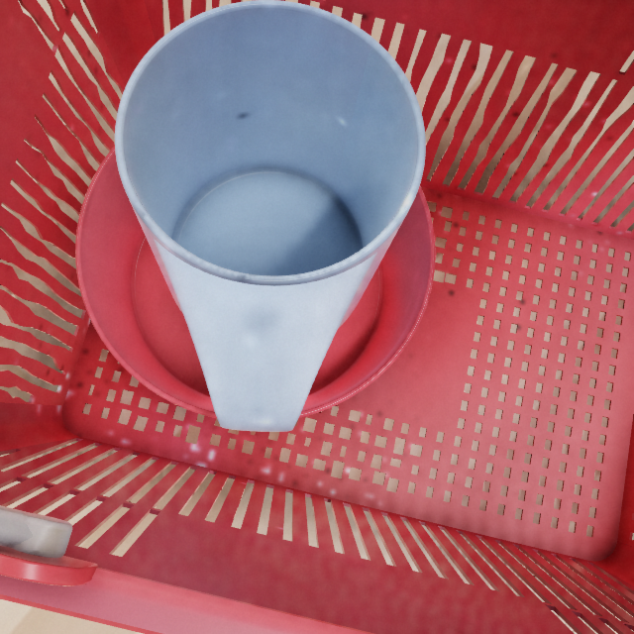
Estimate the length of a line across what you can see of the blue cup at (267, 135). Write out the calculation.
Physical span ≈ 9.0 cm
Endpoints: (215, 8), (343, 322)
Span in the image = sqrt((343 - 215)^2 + (322 - 8)^2) = 339 px
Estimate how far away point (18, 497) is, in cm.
17.8
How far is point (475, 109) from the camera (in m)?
0.265
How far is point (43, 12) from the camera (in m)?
0.219
